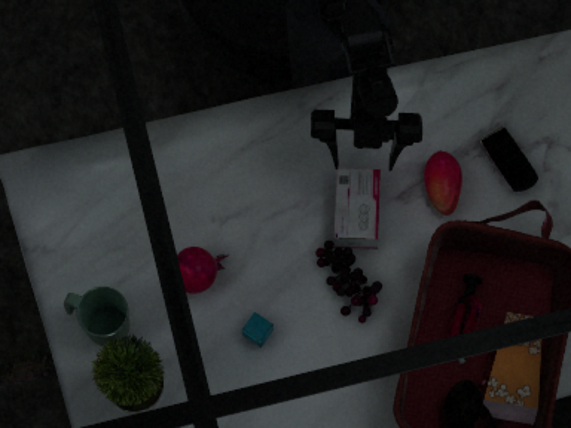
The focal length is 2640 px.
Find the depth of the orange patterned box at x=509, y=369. 4.50 m
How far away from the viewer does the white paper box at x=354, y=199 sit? 4.62 m
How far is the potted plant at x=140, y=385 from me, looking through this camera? 4.38 m
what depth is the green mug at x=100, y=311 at 4.63 m
